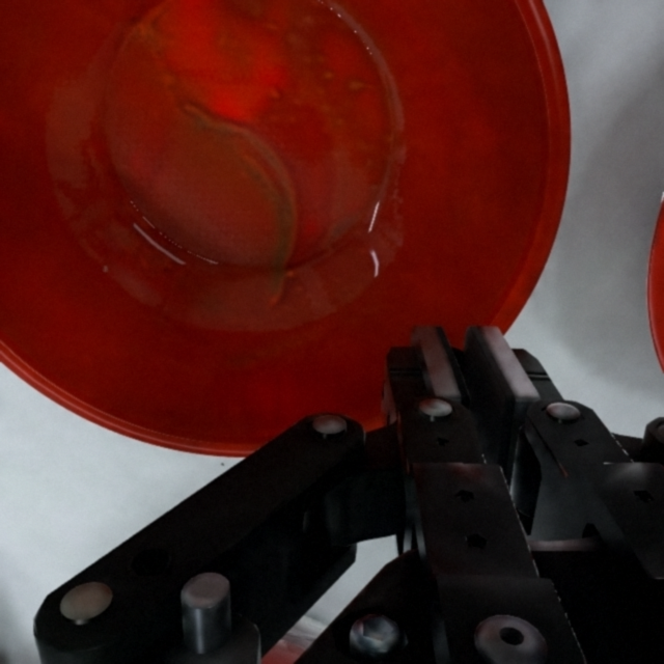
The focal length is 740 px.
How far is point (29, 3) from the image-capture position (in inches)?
7.34

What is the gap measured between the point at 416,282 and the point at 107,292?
95mm

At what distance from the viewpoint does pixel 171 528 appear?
9.6 centimetres

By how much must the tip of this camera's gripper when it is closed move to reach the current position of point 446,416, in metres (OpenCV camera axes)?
(-0.009, 0.007, -0.048)

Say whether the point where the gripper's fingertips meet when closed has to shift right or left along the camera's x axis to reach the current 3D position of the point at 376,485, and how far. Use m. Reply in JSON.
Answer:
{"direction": "left", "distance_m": 0.021}

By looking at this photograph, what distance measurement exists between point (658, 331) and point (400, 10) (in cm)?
11.0

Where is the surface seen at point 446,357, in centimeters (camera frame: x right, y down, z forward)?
(2.3, 0.5, 14.8)

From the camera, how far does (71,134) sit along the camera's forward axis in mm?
217

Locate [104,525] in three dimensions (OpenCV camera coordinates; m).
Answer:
(-0.094, 0.080, 0.308)

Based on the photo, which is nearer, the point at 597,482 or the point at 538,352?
the point at 597,482

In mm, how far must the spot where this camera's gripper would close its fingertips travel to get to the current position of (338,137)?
88

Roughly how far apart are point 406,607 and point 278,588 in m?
0.03

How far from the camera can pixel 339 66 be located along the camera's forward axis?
0.704 ft

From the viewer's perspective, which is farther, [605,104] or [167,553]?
[605,104]

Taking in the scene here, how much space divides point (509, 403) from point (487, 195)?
0.283ft

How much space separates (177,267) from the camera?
241 millimetres

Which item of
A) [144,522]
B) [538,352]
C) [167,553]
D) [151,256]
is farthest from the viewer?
[144,522]

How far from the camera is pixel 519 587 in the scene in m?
0.08

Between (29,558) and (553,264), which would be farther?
(29,558)

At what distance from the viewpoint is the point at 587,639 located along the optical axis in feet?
0.27

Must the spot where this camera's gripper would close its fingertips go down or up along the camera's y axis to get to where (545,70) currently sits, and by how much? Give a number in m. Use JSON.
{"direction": "up", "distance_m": 0.065}

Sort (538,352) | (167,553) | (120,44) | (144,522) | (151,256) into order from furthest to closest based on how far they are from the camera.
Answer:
(144,522)
(538,352)
(151,256)
(120,44)
(167,553)

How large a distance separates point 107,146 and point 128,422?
0.274 feet

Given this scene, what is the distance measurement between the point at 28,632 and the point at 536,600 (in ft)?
1.07

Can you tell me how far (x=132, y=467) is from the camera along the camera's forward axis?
11.52 inches

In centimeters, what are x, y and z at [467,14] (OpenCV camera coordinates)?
(3.3, -7.7, 17.9)

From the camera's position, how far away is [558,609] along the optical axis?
7.5cm
